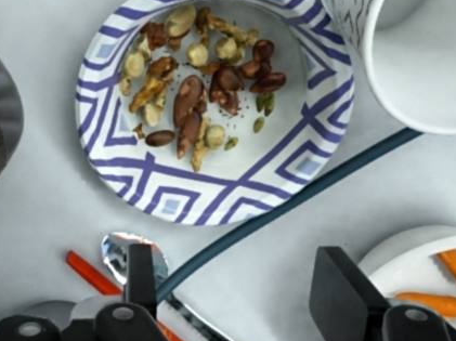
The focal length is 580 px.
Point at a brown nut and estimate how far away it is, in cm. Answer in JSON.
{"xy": [186, 102], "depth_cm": 33.7}
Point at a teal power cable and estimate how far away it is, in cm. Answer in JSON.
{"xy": [385, 147], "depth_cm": 34.1}
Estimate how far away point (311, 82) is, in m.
0.336
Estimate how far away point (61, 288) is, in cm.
42.9
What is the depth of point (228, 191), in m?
0.360
